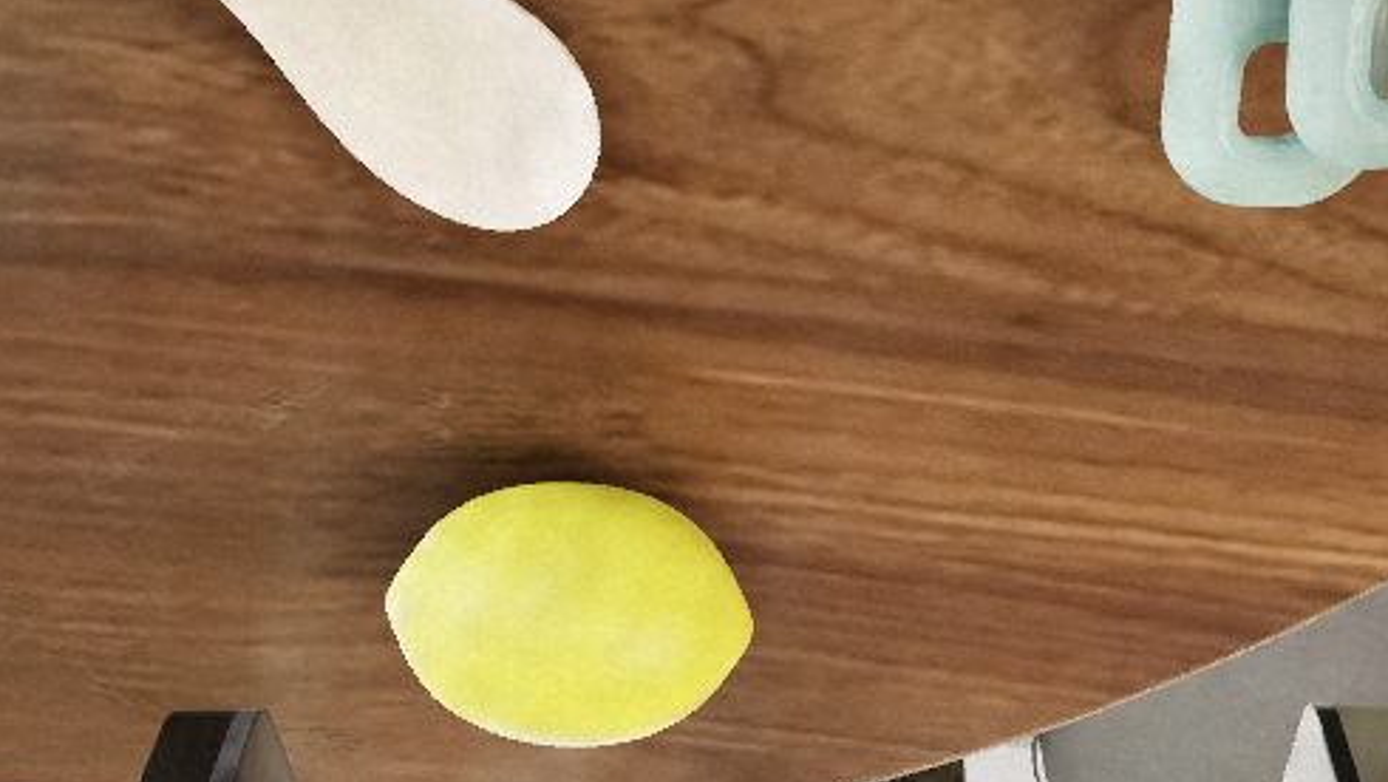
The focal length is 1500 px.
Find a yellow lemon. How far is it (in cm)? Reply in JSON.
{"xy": [664, 610], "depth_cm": 25.1}
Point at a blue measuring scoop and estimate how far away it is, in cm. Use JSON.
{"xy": [1327, 89], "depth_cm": 13.7}
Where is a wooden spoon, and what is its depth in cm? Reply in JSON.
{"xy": [522, 120], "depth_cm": 22.5}
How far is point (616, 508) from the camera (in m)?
0.26
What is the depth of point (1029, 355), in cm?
25.7
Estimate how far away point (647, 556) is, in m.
0.25
